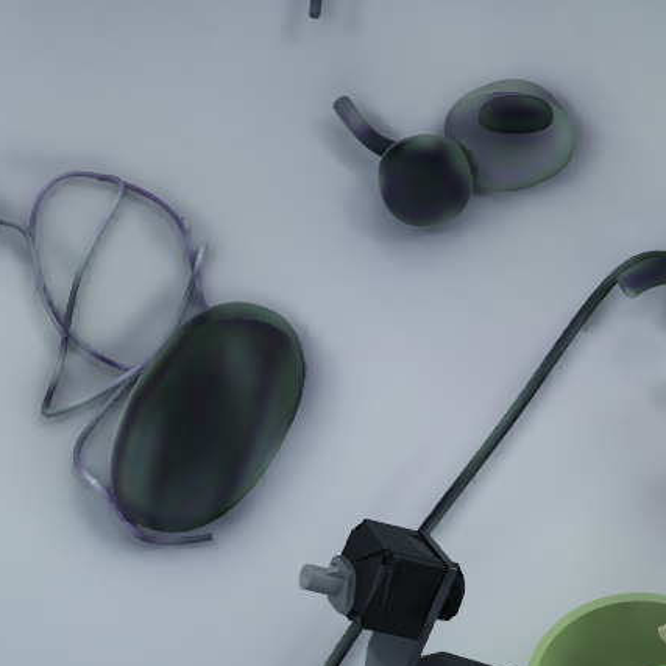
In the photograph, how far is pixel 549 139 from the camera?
154.8cm

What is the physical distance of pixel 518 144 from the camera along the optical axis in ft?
5.070

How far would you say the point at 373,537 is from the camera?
1.086 metres

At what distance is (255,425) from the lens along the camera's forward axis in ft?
4.811

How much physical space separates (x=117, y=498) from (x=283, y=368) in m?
0.082

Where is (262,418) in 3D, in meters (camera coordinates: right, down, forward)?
(-0.027, 0.033, 1.469)

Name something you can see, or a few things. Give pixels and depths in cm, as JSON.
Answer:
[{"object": "black wired mouse", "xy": [223, 431], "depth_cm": 146.0}]

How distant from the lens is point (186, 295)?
152.3cm

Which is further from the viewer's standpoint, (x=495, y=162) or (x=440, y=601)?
(x=495, y=162)

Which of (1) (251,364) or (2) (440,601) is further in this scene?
(1) (251,364)

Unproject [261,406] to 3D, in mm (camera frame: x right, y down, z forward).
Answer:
(-28, 28, 1470)

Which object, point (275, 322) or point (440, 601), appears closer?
point (440, 601)

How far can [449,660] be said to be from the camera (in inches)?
45.94

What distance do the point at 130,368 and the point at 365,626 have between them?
1.430 ft

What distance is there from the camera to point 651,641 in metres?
1.360

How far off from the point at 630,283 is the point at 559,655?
0.658 feet

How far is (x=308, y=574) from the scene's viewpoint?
1090mm

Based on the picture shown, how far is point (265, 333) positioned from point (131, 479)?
0.081 meters
